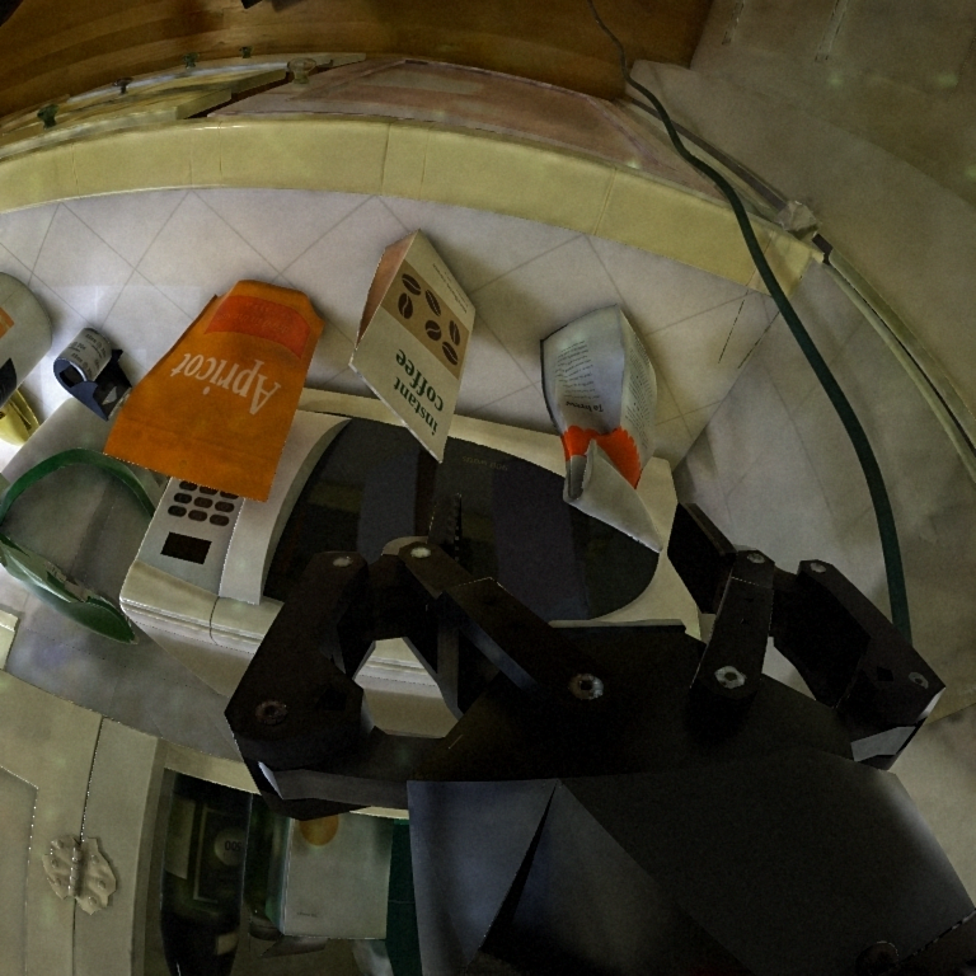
Left or right: which way must the jaws travel to line up with the instant coffee box seen at (398, 342)?

left

how far is the hand from the silver bag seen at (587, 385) at the finger tips
Answer in millimetres.

approximately 199 millimeters

distance left right from fingers to the orange packet seen at (234, 409) (millimetres)?

202 millimeters to the left

How far are the pincers' tips from the spot at (721, 223) (millimetres)?

approximately 278 millimeters

my fingertips and the spot at (351, 397): how far apart (millimetres)?

approximately 311 millimeters

What's the z-distance of the instant coffee box seen at (398, 342) from the camera (millimetres)?

approximately 264 millimeters

how far r the fingers from the spot at (423, 498)
Answer in millimetres.

approximately 224 millimeters

Forward distance along the tool axis, fingertips to the orange packet seen at (234, 409) (millimetres)?

approximately 145 millimeters

